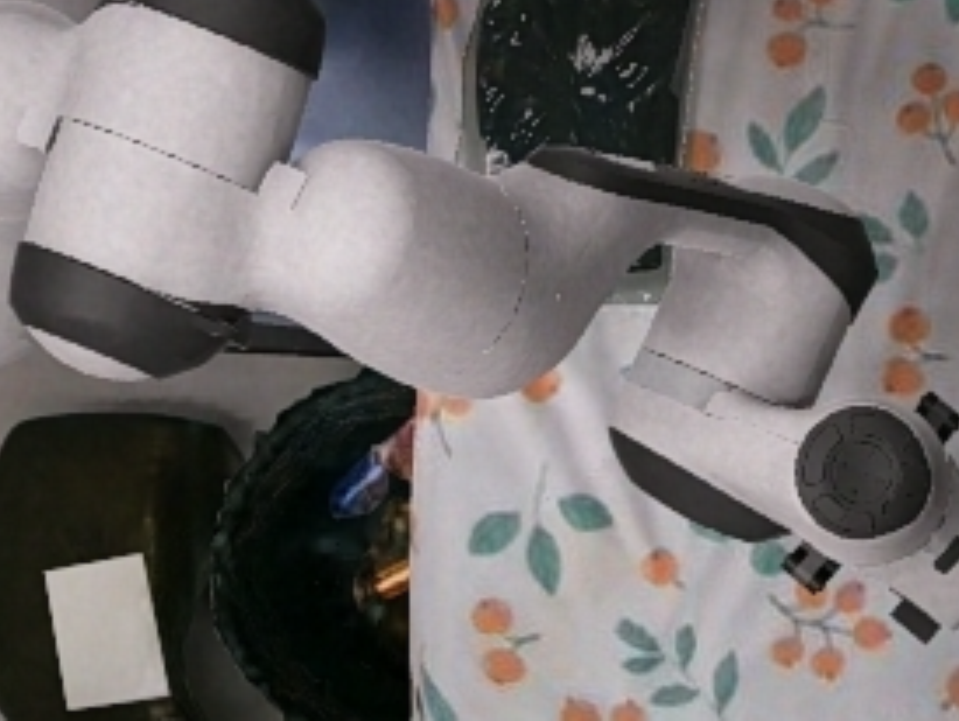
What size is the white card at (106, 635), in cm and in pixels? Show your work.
Real size ~ 9.0 cm
Edge pixels: (93, 564), (119, 702)
Size in the image = sqrt((119 - 93)**2 + (702 - 564)**2) = 140 px
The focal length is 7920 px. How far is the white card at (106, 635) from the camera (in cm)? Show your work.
Depth = focal length * real size / size in the image = 7920 * 9.0 / 140 = 509.1 cm
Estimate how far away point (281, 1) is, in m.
3.85
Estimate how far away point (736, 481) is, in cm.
408.9
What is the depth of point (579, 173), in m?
3.97
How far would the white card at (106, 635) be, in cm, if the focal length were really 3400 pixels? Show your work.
Depth = focal length * real size / size in the image = 3400 * 9.0 / 140 = 218.6 cm
